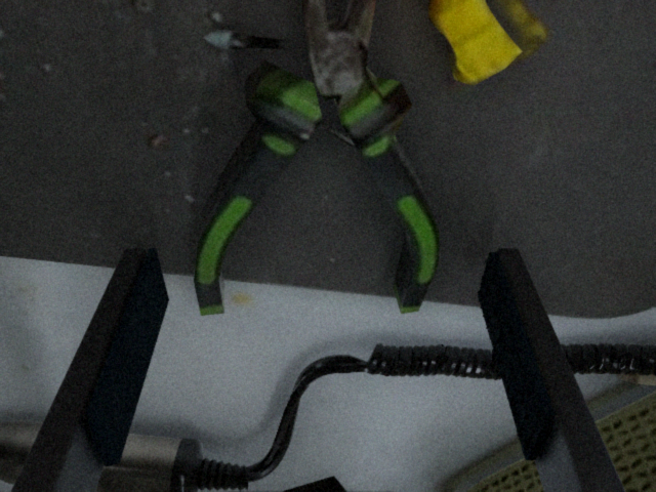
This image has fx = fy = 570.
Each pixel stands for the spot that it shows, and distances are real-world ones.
[INFO] pixel <262, 68> ↔ pixel <431, 126> distance: 47 millimeters.
[INFO] line length pixel <267, 49> to pixel <542, 380>: 98 millimeters.
[INFO] front-most of pixel <148, 310>, pixel <551, 354>: Pixel <551, 354>.
[INFO] pixel <267, 49> observed depth: 135 millimeters.
[INFO] more distant of pixel <399, 211> / pixel <542, 380>: Pixel <399, 211>.
[INFO] depth at pixel <262, 68>: 129 millimeters.
